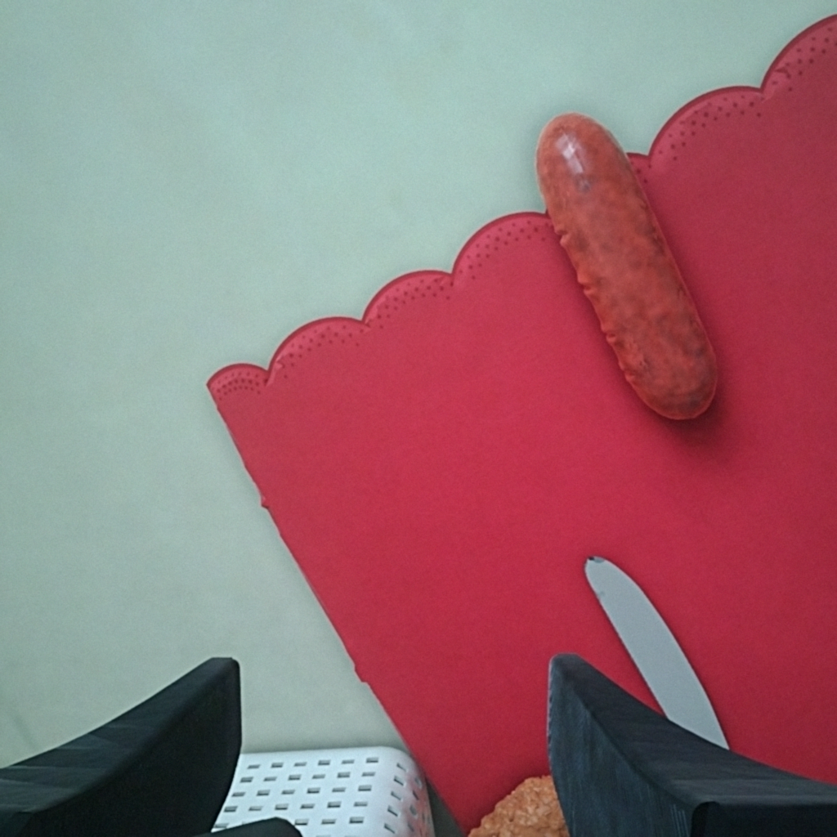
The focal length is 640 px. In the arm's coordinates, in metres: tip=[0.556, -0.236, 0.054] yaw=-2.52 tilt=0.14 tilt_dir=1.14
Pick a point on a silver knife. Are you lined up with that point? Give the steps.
Silver knife: pixel (639, 627)
Where the gripper would land: (436, 540)
Offset right in the image ≈ 0.070 m
Offset up in the image ≈ -0.027 m
Image right, in the arm's axes = (cos(yaw), sin(yaw)) = (cos(-2.52), sin(-2.52)) = (-0.813, -0.582)
Image up, in the arm's axes = (-sin(yaw), cos(yaw)) = (0.582, -0.813)
Move = offset right · image right + offset up · image up = 0.070 · (-0.813, -0.582) + (-0.027) · (0.582, -0.813) = (-0.073, -0.019) m
Target = tip + move = (0.556, -0.236) + (-0.073, -0.019) = (0.483, -0.255) m
Distance to move = √((-0.073)² + (-0.019)²) = 0.075 m
Lined up (within 0.02 m)? 0.075 ≥ 0.02, so no
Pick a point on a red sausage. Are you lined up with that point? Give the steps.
Red sausage: pixel (615, 207)
Where the gripper would land: (436, 540)
Offset right in the image ≈ 0.050 m
Offset up in the image ≈ 0.108 m
Image right, in the arm's axes = (cos(yaw), sin(yaw)) = (cos(-2.52), sin(-2.52)) = (-0.813, -0.582)
Image up, in the arm's axes = (-sin(yaw), cos(yaw)) = (0.582, -0.813)
Move = offset right · image right + offset up · image up = 0.050 · (-0.813, -0.582) + 0.108 · (0.582, -0.813) = (0.022, -0.117) m
Target = tip + move = (0.556, -0.236) + (0.022, -0.117) = (0.578, -0.353) m
Distance to move = √(0.022² + (-0.117)²) = 0.119 m
Lined up (within 0.02 m)? 0.119 ≥ 0.02, so no
